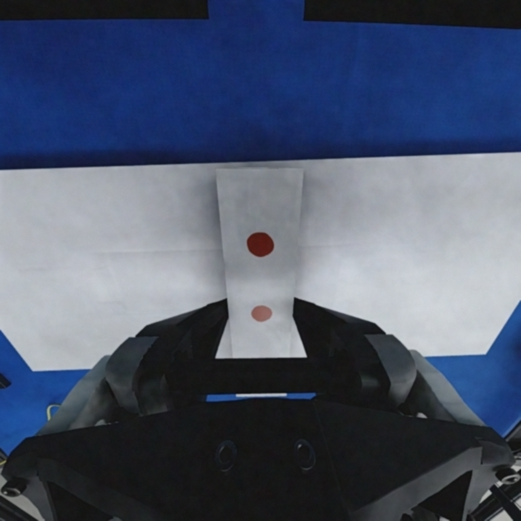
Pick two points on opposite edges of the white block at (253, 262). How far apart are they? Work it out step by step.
Real size ≈ 5.4 cm
Edge pixels: (223, 262), (296, 262)
Size in pixels = 296 - 223 = 73 px
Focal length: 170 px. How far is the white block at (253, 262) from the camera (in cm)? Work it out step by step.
Distance from the camera = focal length × real size / size in pixels = 170 × 5.4 / 73 = 12.6 cm
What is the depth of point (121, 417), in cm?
6.7
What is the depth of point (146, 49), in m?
0.118
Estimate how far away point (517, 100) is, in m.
0.131
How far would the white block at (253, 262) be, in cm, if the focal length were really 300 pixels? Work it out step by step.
Distance from the camera = focal length × real size / size in pixels = 300 × 5.4 / 73 = 22.2 cm
